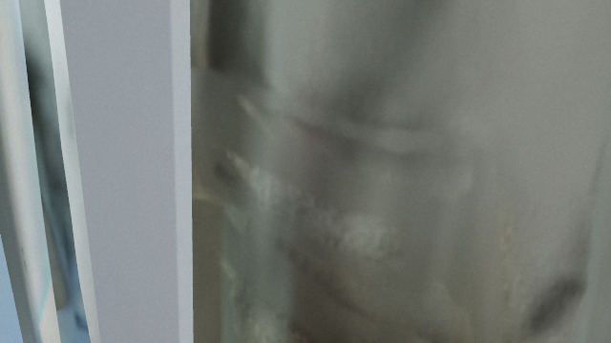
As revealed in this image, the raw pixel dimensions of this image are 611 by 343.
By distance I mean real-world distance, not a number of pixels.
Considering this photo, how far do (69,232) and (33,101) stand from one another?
0.219 m

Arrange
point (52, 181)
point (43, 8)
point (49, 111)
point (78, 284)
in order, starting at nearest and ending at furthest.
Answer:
point (43, 8) → point (49, 111) → point (52, 181) → point (78, 284)

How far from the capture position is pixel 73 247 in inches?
25.37

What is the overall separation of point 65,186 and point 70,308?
0.250 metres

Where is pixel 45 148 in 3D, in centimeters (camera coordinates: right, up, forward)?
(-40.3, 3.6, 59.2)

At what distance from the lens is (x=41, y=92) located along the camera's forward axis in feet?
1.825

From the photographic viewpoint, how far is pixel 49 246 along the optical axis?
0.640 meters

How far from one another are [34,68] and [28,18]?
66mm

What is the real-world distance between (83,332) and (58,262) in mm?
153

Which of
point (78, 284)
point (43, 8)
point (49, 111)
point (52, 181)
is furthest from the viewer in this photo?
point (78, 284)

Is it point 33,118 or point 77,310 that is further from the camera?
point 77,310

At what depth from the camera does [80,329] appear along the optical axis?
711 mm

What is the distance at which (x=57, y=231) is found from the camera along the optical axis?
64.2cm

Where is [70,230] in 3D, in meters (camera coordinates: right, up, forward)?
(-0.391, -0.097, 0.634)

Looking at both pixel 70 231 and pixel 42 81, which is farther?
pixel 70 231

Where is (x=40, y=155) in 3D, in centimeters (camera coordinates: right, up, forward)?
(-41.5, 2.5, 59.8)

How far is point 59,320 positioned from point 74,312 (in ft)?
0.144

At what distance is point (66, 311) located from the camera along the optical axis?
703 mm

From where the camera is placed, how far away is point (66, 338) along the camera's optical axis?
728 millimetres

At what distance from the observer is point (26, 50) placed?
53.9 cm

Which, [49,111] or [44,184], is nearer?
[49,111]

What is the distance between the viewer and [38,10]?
0.520 meters

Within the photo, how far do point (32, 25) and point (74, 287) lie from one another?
1.429ft
